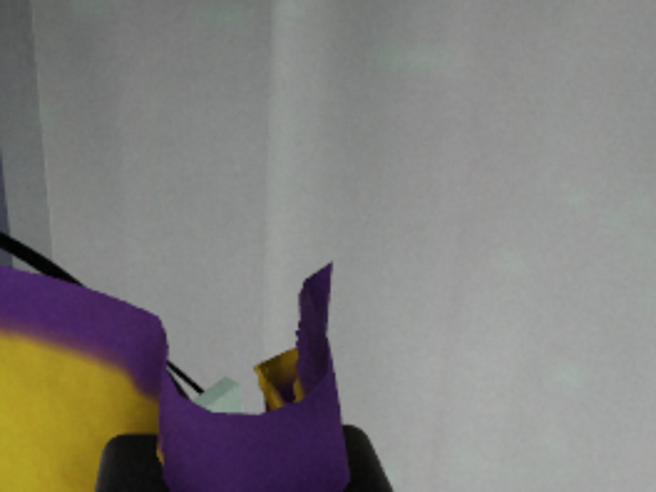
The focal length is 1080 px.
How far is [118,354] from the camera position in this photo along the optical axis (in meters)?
0.088

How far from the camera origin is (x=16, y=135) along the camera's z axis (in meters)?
1.260

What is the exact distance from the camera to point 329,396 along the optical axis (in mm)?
76

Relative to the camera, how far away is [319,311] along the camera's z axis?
8.6 centimetres

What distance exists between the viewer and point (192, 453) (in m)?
0.073

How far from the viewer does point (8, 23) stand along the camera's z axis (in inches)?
46.77
